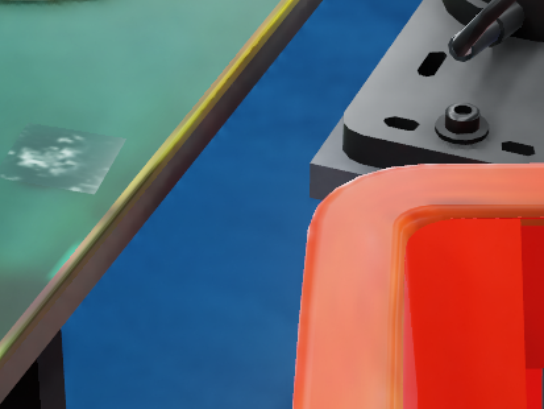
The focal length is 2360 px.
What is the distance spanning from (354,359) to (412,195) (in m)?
0.064

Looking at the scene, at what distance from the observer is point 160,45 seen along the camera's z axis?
2.526 ft

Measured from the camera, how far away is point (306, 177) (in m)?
2.057

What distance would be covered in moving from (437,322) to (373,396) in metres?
0.074

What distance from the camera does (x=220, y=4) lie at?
79.2 centimetres

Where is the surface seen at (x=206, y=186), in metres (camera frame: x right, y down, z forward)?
(-0.057, -0.015, 2.044)

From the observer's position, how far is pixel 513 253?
542 mm

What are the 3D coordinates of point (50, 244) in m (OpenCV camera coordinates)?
(-0.063, 0.012, 0.678)

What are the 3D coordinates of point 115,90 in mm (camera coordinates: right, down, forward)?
(-49, -36, 747)

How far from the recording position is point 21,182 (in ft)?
2.310

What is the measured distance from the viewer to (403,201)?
542 millimetres

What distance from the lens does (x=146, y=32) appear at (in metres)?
0.777

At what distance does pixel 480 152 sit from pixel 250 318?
1.229 metres

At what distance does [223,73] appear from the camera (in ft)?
2.480

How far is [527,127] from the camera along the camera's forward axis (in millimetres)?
678

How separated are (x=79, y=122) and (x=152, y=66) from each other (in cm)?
3.9
